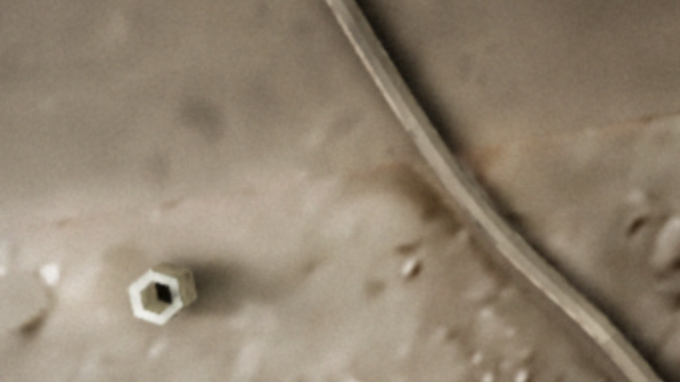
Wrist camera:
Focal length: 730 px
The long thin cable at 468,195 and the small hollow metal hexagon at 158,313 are 13.5 centimeters apart.
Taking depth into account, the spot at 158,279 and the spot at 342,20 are 12.9 centimeters apart.
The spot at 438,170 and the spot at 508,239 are 4.1 centimeters apart.
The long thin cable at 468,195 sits 30.3 centimeters from the camera.
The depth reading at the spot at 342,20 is 30.4 centimeters.
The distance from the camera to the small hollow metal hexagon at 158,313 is 29.6 centimeters.
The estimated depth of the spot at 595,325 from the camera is 30.3 centimeters.
